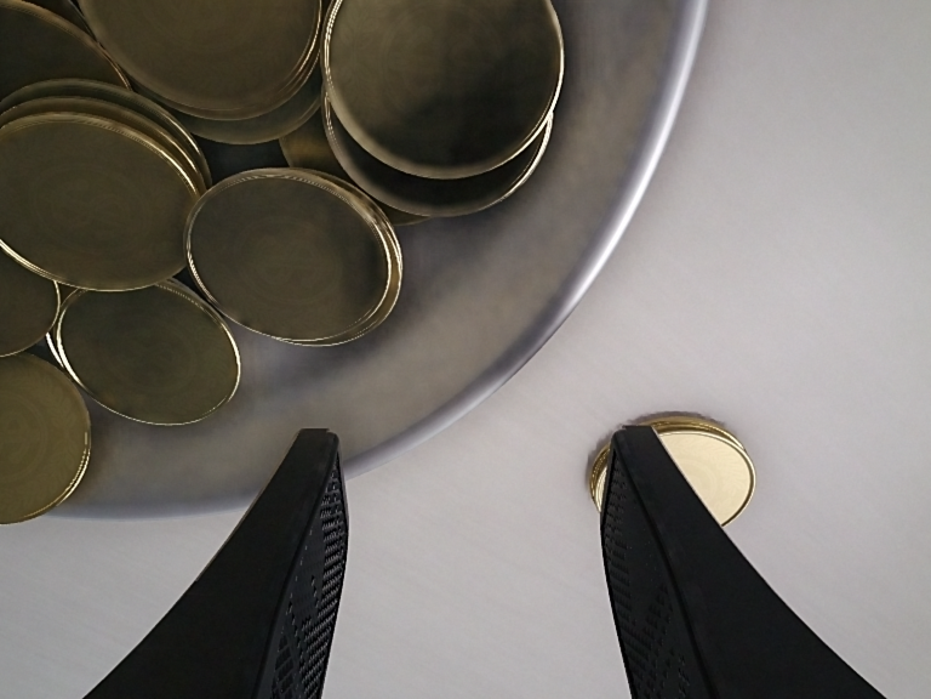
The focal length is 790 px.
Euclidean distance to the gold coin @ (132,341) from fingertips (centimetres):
6.9
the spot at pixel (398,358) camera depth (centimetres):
14.4
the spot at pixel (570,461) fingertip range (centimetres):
4.8
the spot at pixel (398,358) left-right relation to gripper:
left
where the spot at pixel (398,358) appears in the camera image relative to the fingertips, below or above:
above
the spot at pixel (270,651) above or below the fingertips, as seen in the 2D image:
below
